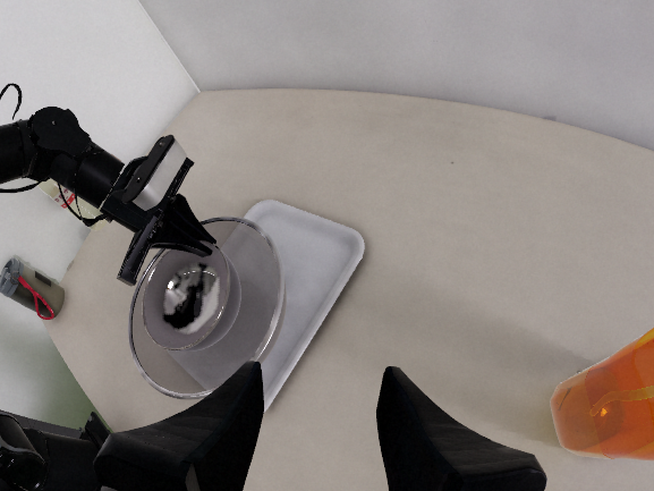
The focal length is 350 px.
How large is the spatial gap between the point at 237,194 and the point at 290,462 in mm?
400

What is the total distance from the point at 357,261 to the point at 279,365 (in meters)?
0.149

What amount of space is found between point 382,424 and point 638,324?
13.74 inches

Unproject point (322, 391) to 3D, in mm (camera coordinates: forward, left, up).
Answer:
(346, 5, -154)

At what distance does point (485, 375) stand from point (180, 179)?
1.302ft

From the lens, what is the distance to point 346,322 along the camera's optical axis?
378 millimetres

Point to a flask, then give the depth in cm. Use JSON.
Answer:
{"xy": [30, 280], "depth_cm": 50.7}

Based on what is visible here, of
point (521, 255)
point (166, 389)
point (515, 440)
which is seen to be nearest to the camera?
point (515, 440)

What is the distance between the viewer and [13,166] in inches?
8.79

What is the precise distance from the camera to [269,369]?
375 millimetres

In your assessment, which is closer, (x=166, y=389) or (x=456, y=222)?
(x=166, y=389)

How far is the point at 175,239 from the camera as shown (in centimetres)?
35.4

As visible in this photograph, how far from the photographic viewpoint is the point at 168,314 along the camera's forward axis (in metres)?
0.409

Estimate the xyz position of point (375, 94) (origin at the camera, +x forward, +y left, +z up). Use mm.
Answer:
(570, -85, 265)

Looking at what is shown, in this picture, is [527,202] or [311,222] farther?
[311,222]

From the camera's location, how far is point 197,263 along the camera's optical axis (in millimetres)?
428

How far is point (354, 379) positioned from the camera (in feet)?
1.124

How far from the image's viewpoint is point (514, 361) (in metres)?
0.297
